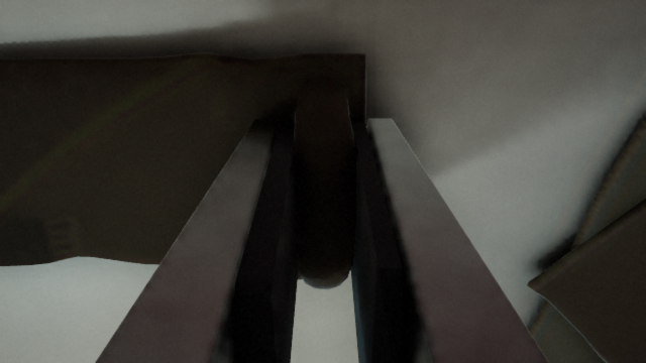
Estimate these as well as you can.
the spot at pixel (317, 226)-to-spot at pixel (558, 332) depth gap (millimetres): 44
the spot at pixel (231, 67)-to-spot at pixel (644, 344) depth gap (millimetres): 32
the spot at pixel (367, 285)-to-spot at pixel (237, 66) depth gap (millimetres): 24
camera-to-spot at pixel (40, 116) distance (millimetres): 79
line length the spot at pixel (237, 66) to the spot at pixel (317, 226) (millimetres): 29
